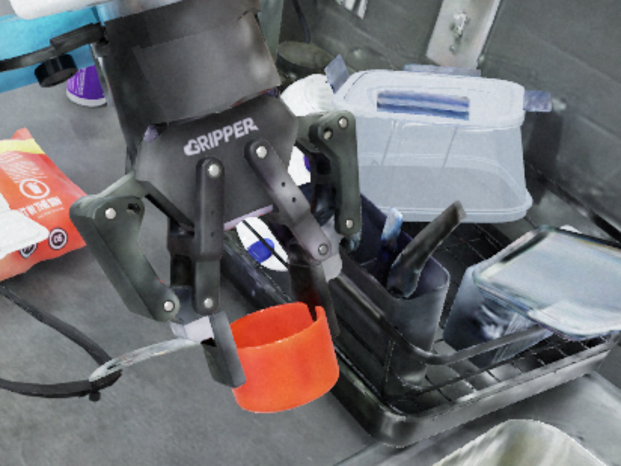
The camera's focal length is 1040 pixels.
[request] I'd like to know which is nearer the camera: the food storage container at <452, 103> or the surface at <231, 131>.
[A] the surface at <231, 131>
[B] the food storage container at <452, 103>
[reply] [A]
[request] From the camera, how far is the red measuring scoop at <267, 350>?
[A] 11.3 centimeters
[B] 22.9 centimeters
[C] 46.4 centimeters
[D] 94.1 centimeters
[reply] [C]
[request] Where along the depth axis is the black dish rack at <419, 356>, counting from the camera?
[A] 35.1 centimeters
[B] 75.2 centimeters
[reply] [B]
[request] Which is closest to the camera between the surface at <183, 343> and the surface at <544, 222>?
[A] the surface at <183, 343>
[B] the surface at <544, 222>
[reply] [A]
[request] How far away does the surface at <463, 14> sit from the point where this was shot?
[A] 107.3 centimeters
[B] 55.9 centimeters
[reply] [A]
[request] Quick one: depth of the surface at <549, 433>?
[A] 154.5 centimeters
[B] 91.7 centimeters
[reply] [B]
[request] I'm checking: the surface at <181, 177> further than 20 centimeters from the camera?
[A] Yes
[B] No
[reply] [A]
[request] please estimate depth for the surface at <181, 151>
[A] 25.4 centimeters
[B] 44.7 centimeters
[reply] [B]
